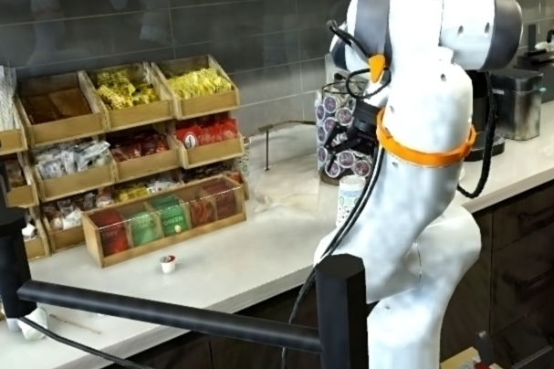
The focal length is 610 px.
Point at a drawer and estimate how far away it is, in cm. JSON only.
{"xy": [513, 289], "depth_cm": 185.4}
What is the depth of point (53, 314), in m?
1.180
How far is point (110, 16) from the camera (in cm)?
155.7
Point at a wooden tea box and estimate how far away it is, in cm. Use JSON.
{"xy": [154, 220], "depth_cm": 139.8}
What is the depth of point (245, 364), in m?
1.299
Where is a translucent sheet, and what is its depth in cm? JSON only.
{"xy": [274, 190], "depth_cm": 172.2}
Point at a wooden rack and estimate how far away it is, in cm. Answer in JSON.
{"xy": [190, 116], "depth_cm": 152.6}
